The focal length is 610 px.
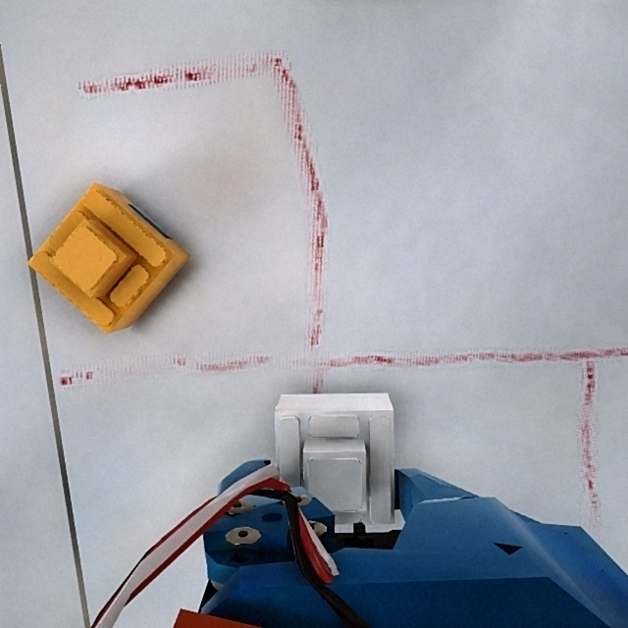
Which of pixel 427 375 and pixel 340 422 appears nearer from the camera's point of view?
pixel 340 422

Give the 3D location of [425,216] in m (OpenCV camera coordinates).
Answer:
(0.036, -0.031, 0.195)

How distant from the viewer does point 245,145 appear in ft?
0.640

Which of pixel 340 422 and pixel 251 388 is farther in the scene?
pixel 251 388

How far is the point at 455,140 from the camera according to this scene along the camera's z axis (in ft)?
0.631

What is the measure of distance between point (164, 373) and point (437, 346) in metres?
0.091

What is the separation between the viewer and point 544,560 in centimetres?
8.8

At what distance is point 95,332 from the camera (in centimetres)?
20.2

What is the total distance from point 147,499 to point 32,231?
98 millimetres

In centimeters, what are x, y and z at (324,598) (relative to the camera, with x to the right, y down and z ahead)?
(0.1, 3.6, 7.6)

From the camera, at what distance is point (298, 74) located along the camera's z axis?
7.58 inches

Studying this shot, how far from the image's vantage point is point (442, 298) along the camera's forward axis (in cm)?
19.6

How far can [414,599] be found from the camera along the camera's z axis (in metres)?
0.077

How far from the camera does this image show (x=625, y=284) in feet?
0.636

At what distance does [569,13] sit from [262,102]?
0.099 m

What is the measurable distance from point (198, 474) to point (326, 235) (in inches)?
3.56
